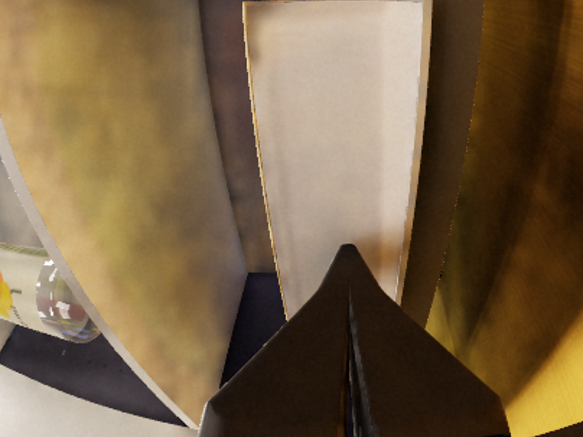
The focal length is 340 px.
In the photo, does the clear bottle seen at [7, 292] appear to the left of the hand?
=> yes
